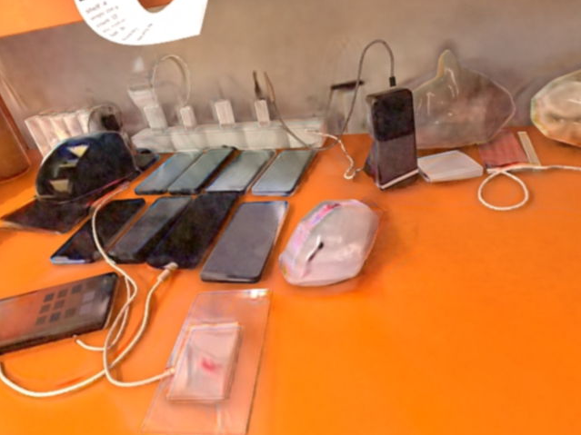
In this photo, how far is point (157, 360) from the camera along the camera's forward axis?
14.68 inches

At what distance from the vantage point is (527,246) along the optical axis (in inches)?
16.86

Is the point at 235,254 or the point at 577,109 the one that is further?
the point at 577,109

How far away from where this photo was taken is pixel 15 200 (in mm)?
767

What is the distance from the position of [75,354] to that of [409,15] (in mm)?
648

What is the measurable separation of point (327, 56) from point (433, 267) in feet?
1.454

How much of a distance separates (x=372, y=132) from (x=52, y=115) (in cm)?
73.5

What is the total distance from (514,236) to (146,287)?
415 millimetres

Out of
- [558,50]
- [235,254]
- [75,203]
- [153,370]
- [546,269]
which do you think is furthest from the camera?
[75,203]

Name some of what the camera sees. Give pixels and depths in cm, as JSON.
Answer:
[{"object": "white power strip", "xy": [243, 133], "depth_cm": 76.8}, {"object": "translucent plastic bag", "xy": [440, 117], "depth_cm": 60.0}, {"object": "white plastic pack", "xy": [345, 232], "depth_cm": 40.9}, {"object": "dark charging cable", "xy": [385, 44], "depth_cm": 51.3}]

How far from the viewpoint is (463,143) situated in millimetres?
627

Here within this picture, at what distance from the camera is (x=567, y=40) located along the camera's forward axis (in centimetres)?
59.9

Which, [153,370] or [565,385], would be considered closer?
[565,385]

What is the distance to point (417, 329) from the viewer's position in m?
0.359

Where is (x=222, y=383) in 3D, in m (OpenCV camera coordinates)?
(-0.057, 0.139, 0.333)

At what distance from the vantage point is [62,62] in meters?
0.875

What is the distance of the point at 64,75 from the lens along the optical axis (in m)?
0.893

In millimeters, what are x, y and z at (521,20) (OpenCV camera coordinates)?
(333, -285, 602)
